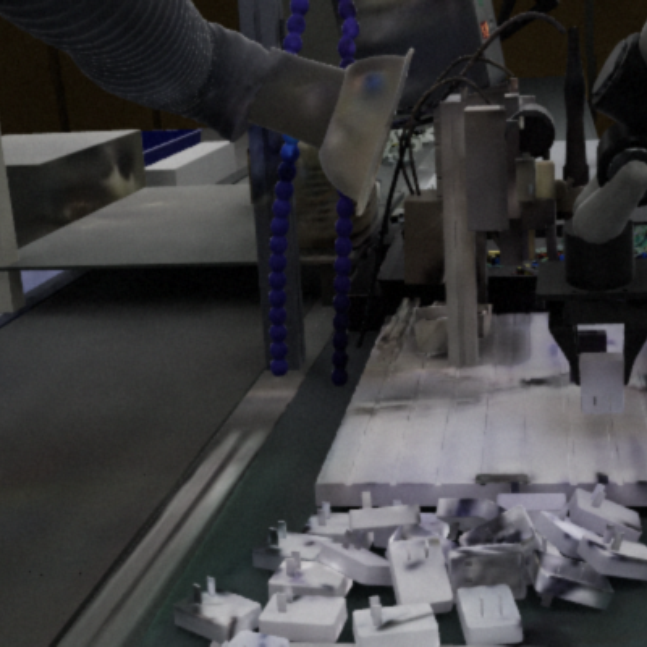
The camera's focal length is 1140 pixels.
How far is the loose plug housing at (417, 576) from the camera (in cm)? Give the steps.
Actual size ≈ 3.8 cm
Opposite edges: (393, 582), (446, 571)
Apparent size = √((446 - 393)² + (582 - 571)²) = 54 px
Distance from the camera = focal length · actual size / apparent size = 1140 · 3.8 / 54 = 80.2 cm
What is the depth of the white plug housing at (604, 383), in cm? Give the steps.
Actual size ≈ 3.7 cm
Opposite edges: (580, 383), (624, 383)
Apparent size = 624 - 580 = 44 px
Distance from the camera = focal length · actual size / apparent size = 1140 · 3.7 / 44 = 95.9 cm
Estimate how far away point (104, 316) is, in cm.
164.4
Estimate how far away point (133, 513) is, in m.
0.99
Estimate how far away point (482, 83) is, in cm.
120.9
